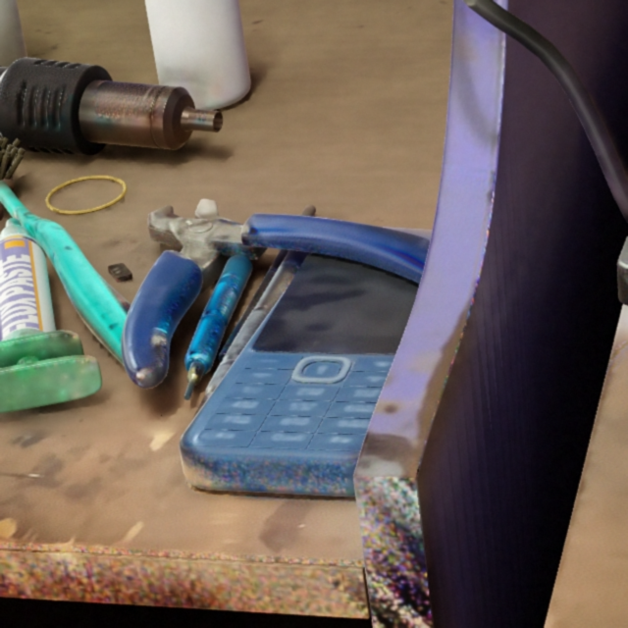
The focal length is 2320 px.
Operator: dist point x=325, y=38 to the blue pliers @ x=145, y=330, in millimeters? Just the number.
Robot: 267
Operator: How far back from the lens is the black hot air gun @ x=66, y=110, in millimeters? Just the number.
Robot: 817
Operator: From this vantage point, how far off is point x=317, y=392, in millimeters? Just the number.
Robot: 639
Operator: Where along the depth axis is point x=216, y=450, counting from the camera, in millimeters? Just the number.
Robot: 620
